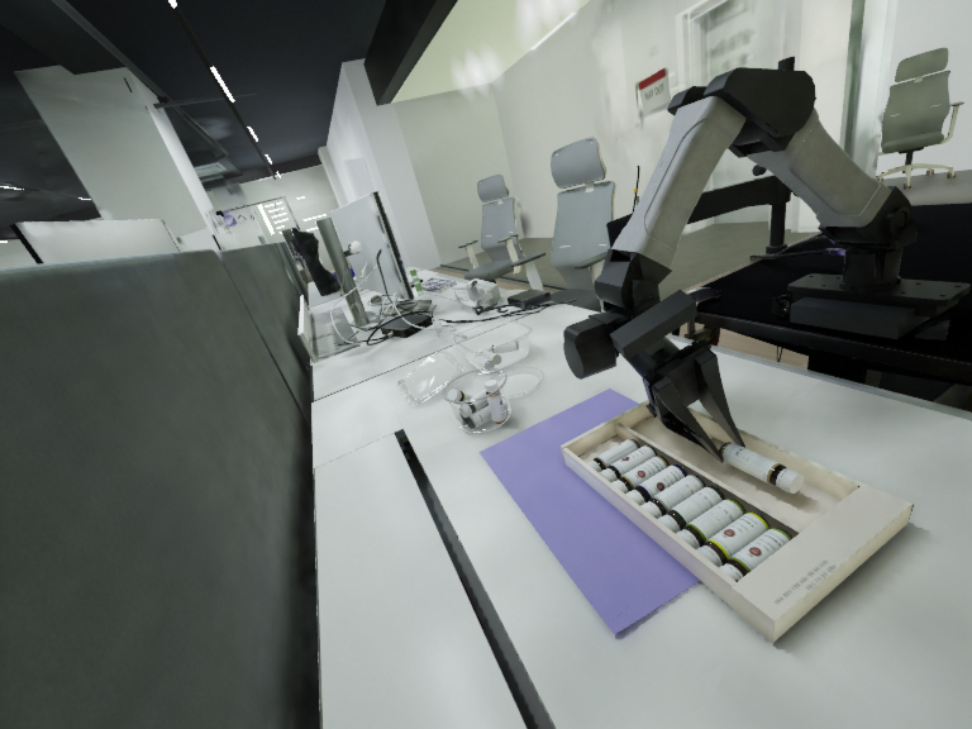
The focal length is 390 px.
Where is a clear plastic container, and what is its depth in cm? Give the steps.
Pixel: (441, 370)
Edges: (399, 385), (531, 329)
Size in the image = √((531 - 399)² + (385 - 329)²) = 143 px
Physical size ≈ 34.1 cm
Distance = focal length · physical size / size in the image = 390 · 34.1 / 143 = 93.0 cm
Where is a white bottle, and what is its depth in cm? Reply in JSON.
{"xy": [742, 460], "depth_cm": 43.2}
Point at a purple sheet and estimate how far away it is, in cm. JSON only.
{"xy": [576, 528], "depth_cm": 44.6}
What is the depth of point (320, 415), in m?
0.916
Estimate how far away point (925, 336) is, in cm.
54.5
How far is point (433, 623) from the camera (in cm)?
39.1
